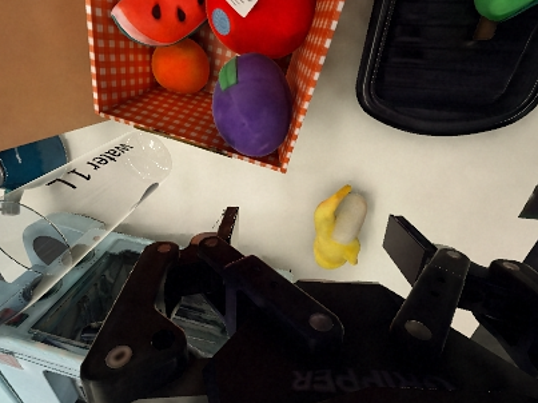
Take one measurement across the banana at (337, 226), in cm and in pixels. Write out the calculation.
Physical span ~ 5.3 cm
Edges: (315, 226), (361, 226)
Span in the image = 361 - 315 = 46 px
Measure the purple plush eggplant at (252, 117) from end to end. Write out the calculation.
Physical span ~ 8.2 cm
Edges: (252, 52), (252, 156)
Span in the image = 156 - 52 = 104 px
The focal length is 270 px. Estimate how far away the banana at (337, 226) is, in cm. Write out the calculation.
Distance from the camera = focal length * physical span / span in the image = 270 * 5.3 / 46 = 31.1 cm
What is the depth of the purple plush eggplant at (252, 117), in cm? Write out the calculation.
Distance from the camera = focal length * physical span / span in the image = 270 * 8.2 / 104 = 21.3 cm
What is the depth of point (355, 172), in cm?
32.7
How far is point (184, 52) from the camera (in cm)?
25.6
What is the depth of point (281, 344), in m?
0.072
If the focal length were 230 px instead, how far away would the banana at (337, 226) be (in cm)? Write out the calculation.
Distance from the camera = focal length * physical span / span in the image = 230 * 5.3 / 46 = 26.5 cm
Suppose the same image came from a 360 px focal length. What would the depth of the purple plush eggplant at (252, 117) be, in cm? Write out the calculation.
Distance from the camera = focal length * physical span / span in the image = 360 * 8.2 / 104 = 28.4 cm
